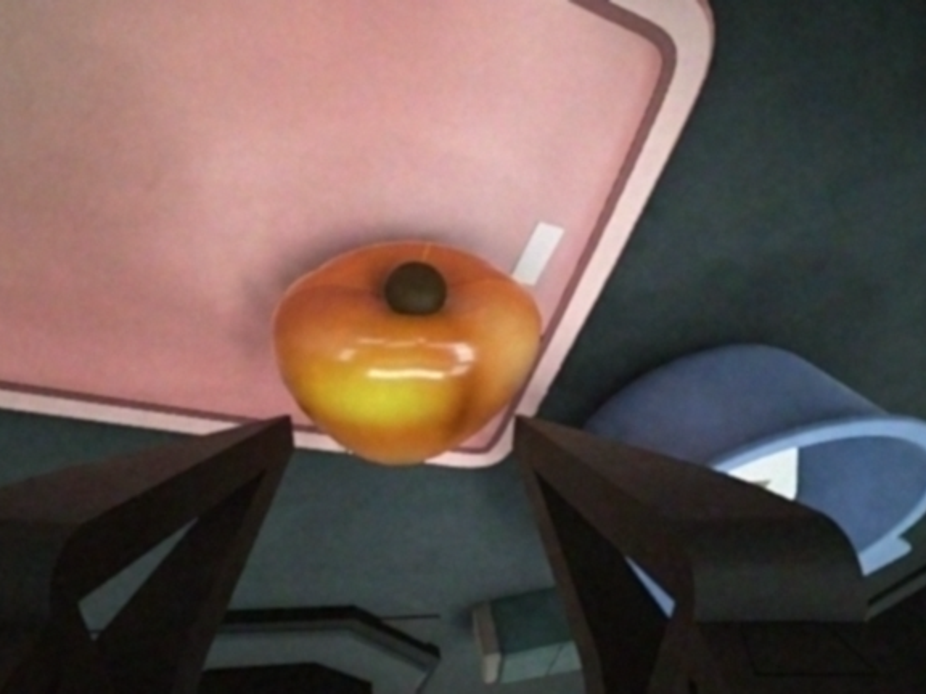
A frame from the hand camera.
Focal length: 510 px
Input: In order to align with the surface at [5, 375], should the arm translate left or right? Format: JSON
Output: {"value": "left"}
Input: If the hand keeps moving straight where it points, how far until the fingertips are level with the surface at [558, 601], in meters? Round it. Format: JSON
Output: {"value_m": 0.08}
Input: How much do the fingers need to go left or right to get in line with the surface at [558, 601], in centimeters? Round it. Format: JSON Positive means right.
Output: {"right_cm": 8}
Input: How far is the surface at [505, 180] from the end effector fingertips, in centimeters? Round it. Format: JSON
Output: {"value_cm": 6}
